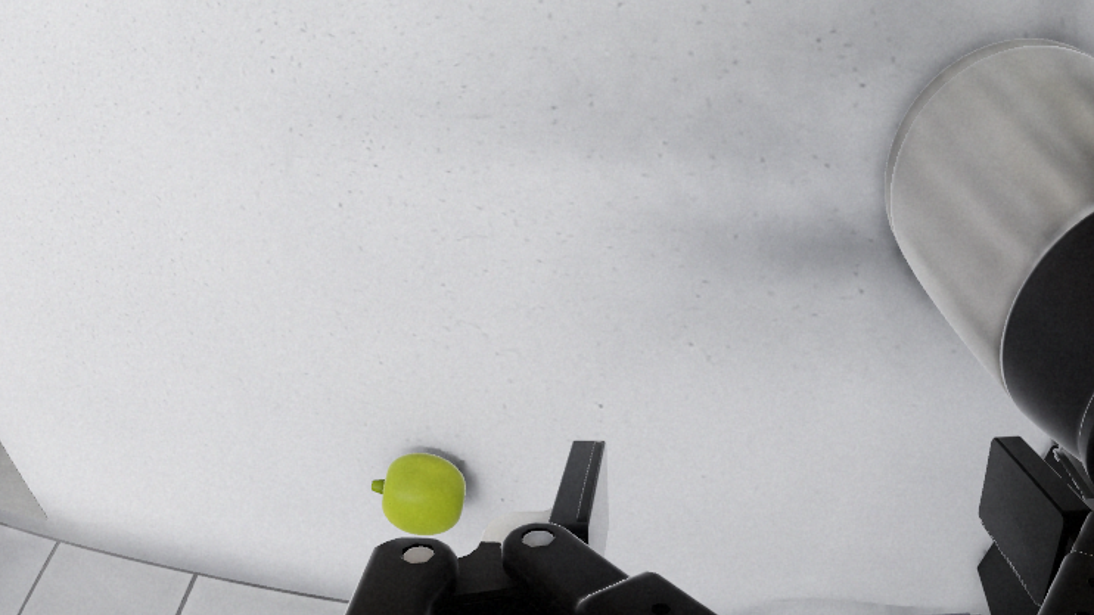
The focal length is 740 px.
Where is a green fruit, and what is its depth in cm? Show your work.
Pixel: (426, 485)
Edges: (392, 461), (452, 526)
Size in pixels = √((452 - 392)² + (526 - 461)²) = 88 px
True size ≈ 6.0 cm
Depth = focal length × true size / size in pixels = 740 × 6.0 / 88 = 50.5 cm
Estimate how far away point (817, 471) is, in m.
0.50
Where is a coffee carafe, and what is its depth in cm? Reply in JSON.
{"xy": [991, 196], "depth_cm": 26.3}
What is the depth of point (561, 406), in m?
0.47
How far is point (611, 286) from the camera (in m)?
0.41
